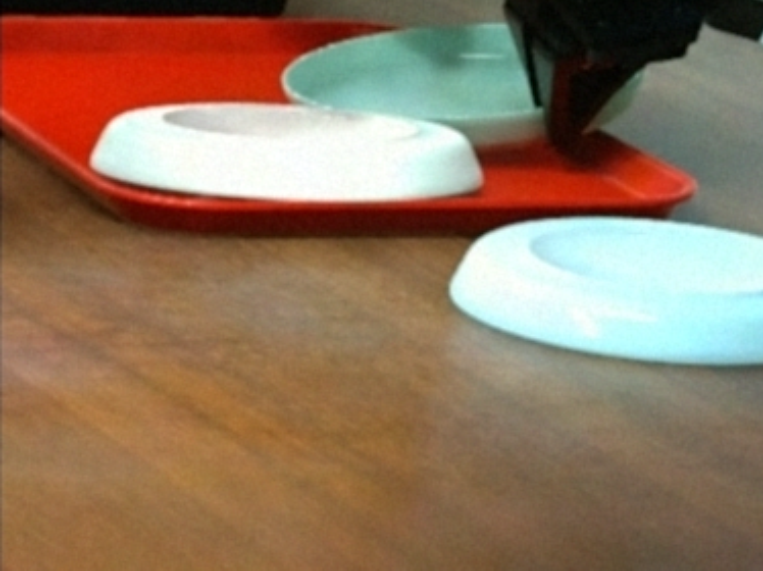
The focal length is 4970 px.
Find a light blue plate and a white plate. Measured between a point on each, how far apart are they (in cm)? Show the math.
Light blue plate: at (741, 306), depth ≈ 212.6 cm
White plate: at (223, 135), depth ≈ 228.8 cm
Gap across the image ≈ 24.8 cm
Depth gap = 228.8 - 212.6 = 16.2 cm
Total distance = √(gap across the image² + depth gap²) = √(24.8² + 16.2²) = 29.6 cm
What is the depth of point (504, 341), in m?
2.12
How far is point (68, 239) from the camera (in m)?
2.22
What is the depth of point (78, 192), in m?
2.31
